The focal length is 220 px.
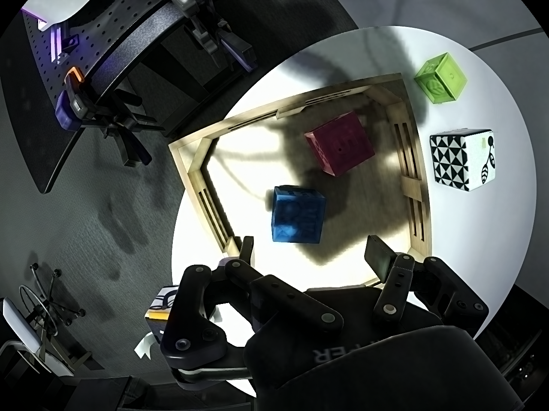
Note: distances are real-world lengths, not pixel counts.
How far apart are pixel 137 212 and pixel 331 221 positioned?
1089mm

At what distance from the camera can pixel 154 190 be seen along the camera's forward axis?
100.3cm

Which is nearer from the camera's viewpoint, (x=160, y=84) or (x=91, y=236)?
(x=160, y=84)

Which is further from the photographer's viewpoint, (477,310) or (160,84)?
(160,84)

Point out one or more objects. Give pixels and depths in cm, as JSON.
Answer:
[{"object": "blue block", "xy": [293, 216], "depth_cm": 23.9}, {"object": "lime green block", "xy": [440, 84], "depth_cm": 21.5}, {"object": "patterned cube", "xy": [455, 159], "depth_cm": 23.1}, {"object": "pink block", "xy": [340, 148], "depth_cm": 22.1}, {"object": "chair", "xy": [58, 271], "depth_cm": 107.8}]

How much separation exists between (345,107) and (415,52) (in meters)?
0.17

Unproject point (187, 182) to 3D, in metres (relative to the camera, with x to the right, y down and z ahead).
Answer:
(-0.093, -0.025, 0.225)

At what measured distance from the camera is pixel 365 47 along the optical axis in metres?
0.24

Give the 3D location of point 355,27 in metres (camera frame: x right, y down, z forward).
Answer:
(0.418, -0.920, 0.825)

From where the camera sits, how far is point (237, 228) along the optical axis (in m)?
0.29

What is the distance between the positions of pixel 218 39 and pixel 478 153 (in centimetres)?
41.7

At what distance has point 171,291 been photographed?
11.82 inches

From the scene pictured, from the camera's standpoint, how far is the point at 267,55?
0.86 meters

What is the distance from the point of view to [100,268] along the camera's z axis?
43.74 inches

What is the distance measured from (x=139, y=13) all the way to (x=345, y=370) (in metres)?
0.38

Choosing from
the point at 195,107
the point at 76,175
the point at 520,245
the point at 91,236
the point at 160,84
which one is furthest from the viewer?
the point at 91,236

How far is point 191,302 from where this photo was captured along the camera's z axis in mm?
80

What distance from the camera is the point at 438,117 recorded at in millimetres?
267
